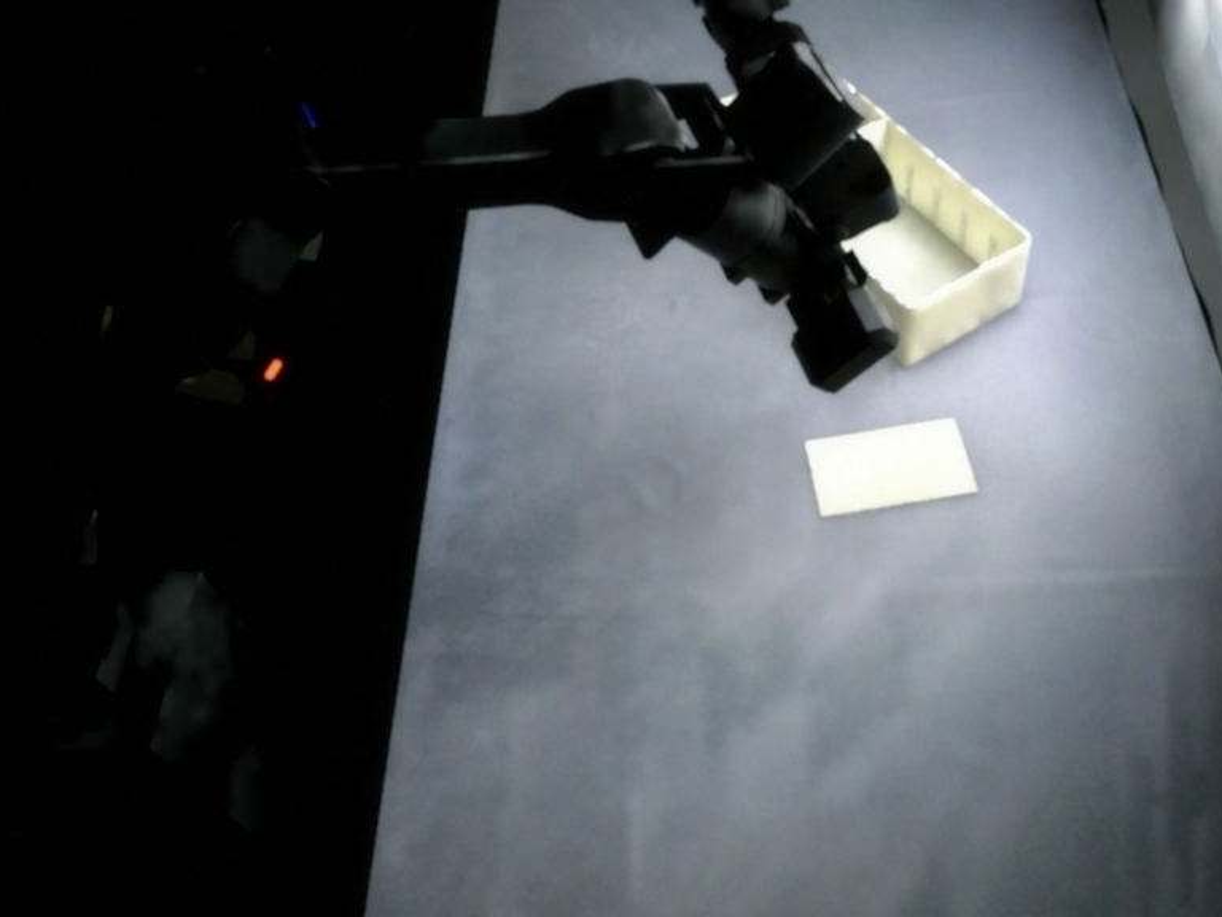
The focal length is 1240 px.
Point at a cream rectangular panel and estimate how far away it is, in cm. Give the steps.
Pixel: (925, 468)
Edges: (813, 480), (965, 455)
Span in the image = √((965 − 813)² + (480 − 455)²) = 154 px
Physical span ≈ 11.2 cm
Distance = focal length × physical span ÷ span in the image = 1240 × 11.2 ÷ 154 = 90.2 cm
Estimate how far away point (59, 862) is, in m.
1.368
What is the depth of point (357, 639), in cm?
146.5
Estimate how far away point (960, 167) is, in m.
1.079
